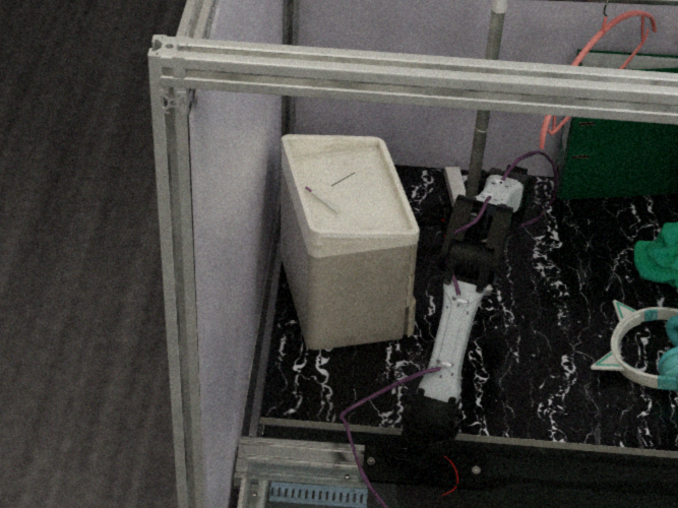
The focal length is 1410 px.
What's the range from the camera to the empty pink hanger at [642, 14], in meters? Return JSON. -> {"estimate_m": 2.57}
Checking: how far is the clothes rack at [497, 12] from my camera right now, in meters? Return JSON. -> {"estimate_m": 2.42}
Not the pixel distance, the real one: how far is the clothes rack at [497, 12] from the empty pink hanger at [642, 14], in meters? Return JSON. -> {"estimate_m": 0.32}
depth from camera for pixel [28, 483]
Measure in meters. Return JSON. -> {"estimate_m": 3.24}
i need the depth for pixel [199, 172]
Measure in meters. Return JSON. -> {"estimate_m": 1.62}
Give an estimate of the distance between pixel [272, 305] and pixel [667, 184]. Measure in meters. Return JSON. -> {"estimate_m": 0.85}
